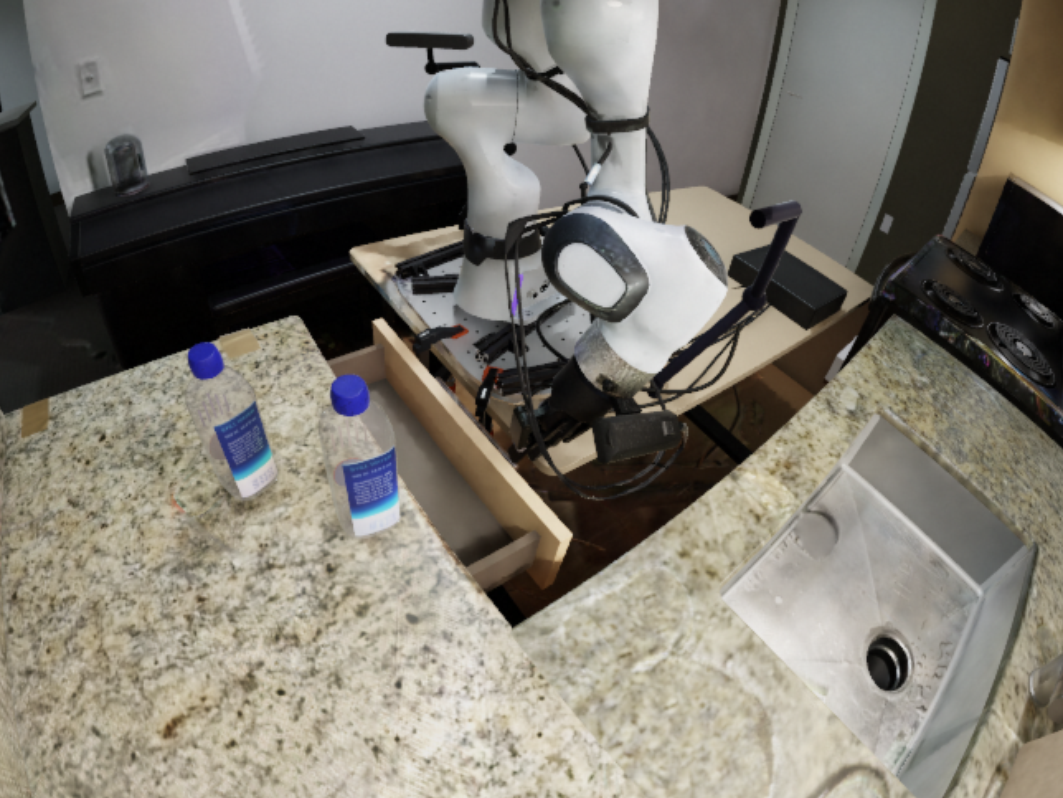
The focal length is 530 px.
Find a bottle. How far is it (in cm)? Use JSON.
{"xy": [354, 441], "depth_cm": 41.9}
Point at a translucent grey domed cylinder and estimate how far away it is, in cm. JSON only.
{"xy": [124, 156], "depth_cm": 127.4}
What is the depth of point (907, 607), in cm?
54.6
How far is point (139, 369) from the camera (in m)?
0.675
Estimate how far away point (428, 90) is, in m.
0.685
